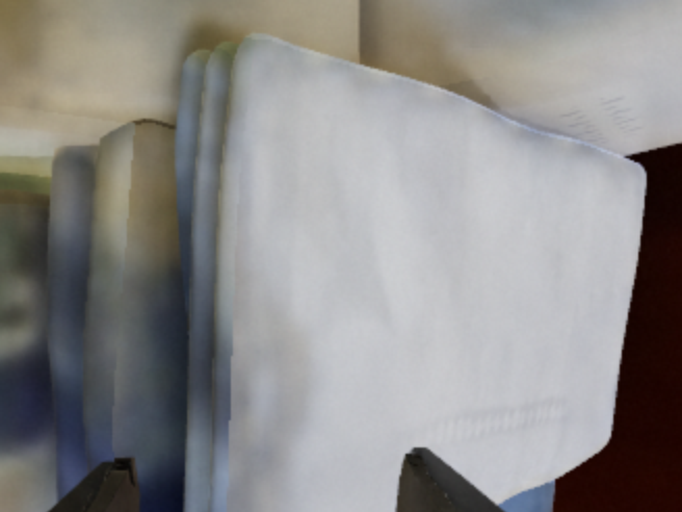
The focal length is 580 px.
(1) What is the Euclidean distance between point x=117, y=157 and the white towel at x=431, y=236?
Solution: Around 7.8 cm
(2) What is the Euclidean distance between point x=452, y=177 and point x=125, y=48?
Solution: Around 8.5 cm
(3) What is the Euclidean distance between point x=300, y=100 and point x=446, y=169?
Solution: Around 5.3 cm
(4) What is the Euclidean distance between point x=283, y=496 and point x=109, y=221?
Solution: Around 6.7 cm
(5) point x=446, y=169 or point x=109, y=221 nearer to camera
Solution: Point x=109, y=221
(6) Point x=300, y=100 and point x=452, y=177: which of them is farther from the lens?
Solution: Point x=452, y=177
(7) Given point x=117, y=157 and the white towel at x=431, y=236, return the one closer to the camera.
Solution: Point x=117, y=157
